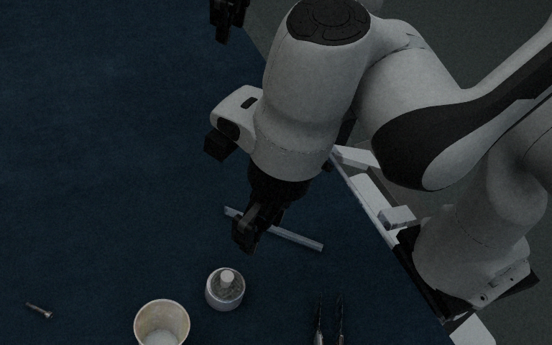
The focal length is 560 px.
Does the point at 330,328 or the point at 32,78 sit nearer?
the point at 330,328

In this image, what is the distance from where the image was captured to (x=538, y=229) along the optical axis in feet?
6.95

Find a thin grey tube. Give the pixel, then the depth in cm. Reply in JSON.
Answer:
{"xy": [287, 233], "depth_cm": 97.0}

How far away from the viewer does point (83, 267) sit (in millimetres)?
873

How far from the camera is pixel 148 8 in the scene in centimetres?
130.0

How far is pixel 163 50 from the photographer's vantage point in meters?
1.22

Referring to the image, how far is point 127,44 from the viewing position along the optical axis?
1210 mm

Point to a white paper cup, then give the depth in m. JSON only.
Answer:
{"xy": [171, 328], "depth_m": 0.823}

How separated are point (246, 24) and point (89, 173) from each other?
1.72m

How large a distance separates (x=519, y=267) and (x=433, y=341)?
0.23 meters

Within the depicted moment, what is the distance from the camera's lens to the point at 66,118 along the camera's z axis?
1.05 meters

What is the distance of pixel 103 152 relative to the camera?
40.15 inches

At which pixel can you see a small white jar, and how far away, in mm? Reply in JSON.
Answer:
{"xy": [235, 292], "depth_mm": 861}

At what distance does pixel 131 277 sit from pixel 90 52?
0.54 m

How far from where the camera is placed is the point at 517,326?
183.4 cm

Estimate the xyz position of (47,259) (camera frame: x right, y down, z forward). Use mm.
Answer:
(-354, 135, 871)

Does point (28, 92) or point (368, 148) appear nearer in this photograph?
point (28, 92)

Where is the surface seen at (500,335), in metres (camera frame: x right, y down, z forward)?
(0.722, 0.523, 1.802)

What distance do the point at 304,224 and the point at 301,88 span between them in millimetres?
549

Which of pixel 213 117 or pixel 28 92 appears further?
pixel 28 92
